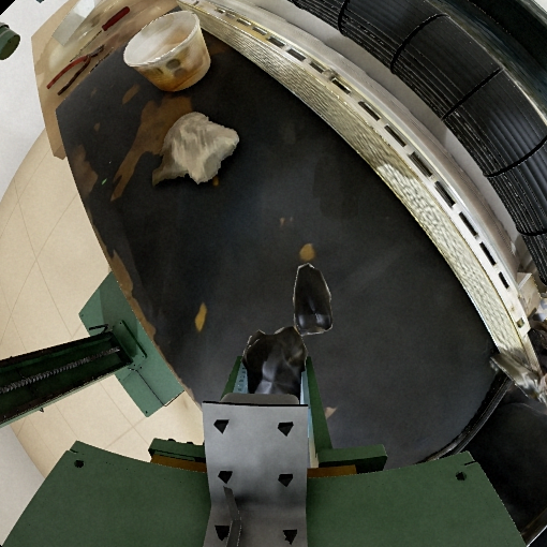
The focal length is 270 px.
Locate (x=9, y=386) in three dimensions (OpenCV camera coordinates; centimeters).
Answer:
(-60.8, 24.8, 36.2)

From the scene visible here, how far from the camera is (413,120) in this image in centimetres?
24.0

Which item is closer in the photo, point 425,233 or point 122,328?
point 425,233

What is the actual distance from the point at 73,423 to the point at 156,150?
1.853m

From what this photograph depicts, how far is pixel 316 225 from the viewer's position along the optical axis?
0.279 metres

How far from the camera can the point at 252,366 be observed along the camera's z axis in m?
0.143

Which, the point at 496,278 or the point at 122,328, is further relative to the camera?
the point at 122,328

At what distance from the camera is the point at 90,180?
12.91 inches

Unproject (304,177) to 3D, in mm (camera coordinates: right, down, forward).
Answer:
(33, -106, 282)

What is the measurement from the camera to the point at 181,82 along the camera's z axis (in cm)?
28.9

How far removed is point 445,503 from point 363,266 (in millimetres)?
241

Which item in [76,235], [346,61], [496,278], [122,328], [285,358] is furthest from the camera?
[76,235]

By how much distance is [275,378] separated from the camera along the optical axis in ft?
0.465

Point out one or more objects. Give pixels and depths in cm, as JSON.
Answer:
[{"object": "air conditioner housing", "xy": [459, 74], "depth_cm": 13.8}, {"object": "beige rag", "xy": [195, 150], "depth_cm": 27.7}, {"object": "white plastic cup", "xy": [163, 52], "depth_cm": 29.3}]

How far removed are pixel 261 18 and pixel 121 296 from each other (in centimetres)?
92.8

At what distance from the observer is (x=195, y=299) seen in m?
0.298

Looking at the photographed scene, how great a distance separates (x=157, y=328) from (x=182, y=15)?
0.425 metres

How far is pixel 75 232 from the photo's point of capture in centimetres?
120.2
